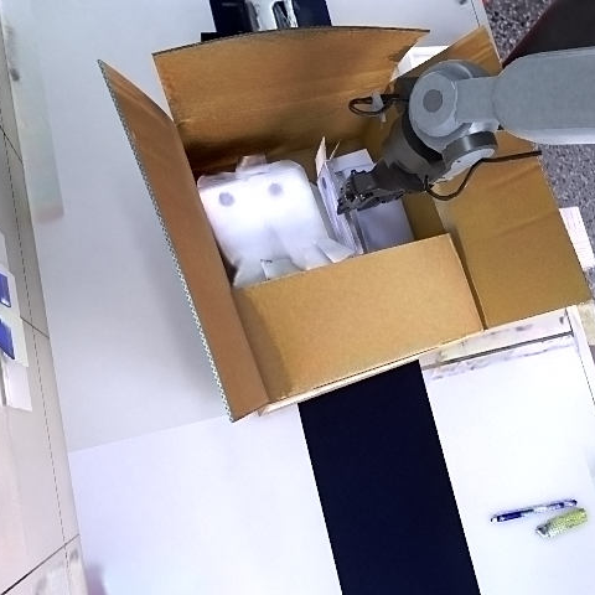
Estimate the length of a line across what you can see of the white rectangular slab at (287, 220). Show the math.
Physical size ≈ 7.7 cm
Endpoints: (266, 228), (318, 210)
Apparent size = √((318 − 266)² + (228 − 210)²) = 55 px
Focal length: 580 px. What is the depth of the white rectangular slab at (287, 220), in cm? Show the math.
Depth = focal length × physical size / apparent size = 580 × 7.7 / 55 = 81.2 cm
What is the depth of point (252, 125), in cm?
82.2
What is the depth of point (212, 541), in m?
0.777
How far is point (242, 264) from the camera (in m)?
0.764
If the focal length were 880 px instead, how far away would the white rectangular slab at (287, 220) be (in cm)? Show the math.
Depth = focal length × physical size / apparent size = 880 × 7.7 / 55 = 123.2 cm
